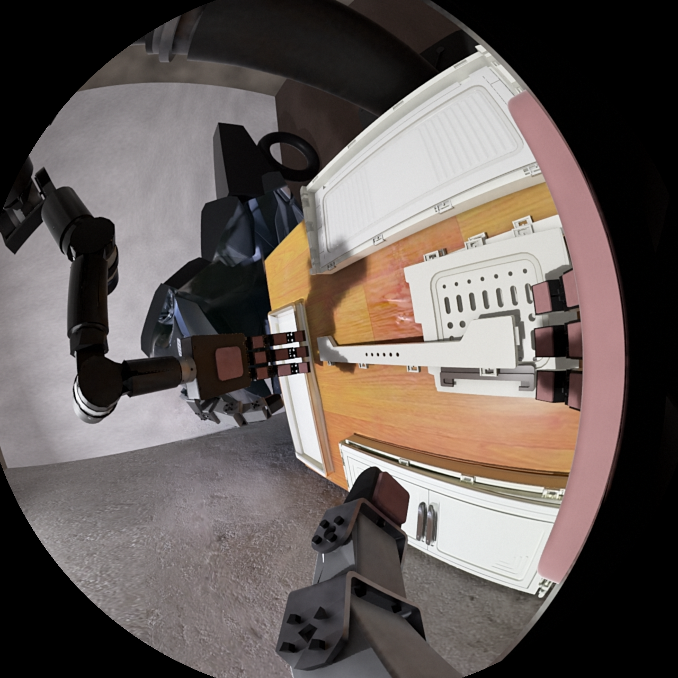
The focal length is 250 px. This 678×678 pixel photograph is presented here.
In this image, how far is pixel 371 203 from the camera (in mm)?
360

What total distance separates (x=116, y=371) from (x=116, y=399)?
0.126 feet

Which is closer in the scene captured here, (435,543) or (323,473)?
(435,543)

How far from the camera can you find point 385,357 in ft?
1.276

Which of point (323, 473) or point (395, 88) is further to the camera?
point (323, 473)

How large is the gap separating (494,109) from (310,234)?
1.347ft

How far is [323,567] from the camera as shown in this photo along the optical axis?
0.060 m

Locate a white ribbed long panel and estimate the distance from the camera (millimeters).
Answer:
(395,191), 317 millimeters

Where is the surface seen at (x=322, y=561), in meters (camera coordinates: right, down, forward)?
(-0.006, 0.080, 0.064)

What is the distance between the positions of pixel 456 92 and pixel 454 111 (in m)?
0.036

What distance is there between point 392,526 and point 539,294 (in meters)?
0.196

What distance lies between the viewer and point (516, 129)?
6.05 inches

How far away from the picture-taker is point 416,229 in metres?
0.321

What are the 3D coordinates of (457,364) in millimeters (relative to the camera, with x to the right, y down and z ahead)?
(144, 31, 277)

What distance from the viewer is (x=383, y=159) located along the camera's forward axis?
32.8 centimetres

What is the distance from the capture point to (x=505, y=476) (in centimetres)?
24.4

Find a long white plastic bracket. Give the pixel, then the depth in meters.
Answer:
[485, 338], 0.241 meters

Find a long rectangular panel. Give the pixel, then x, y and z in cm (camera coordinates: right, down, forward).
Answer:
[553,497], at (25.8, 19.1, 17.5)

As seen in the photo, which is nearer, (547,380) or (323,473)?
(547,380)

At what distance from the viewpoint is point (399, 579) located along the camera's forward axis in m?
0.058
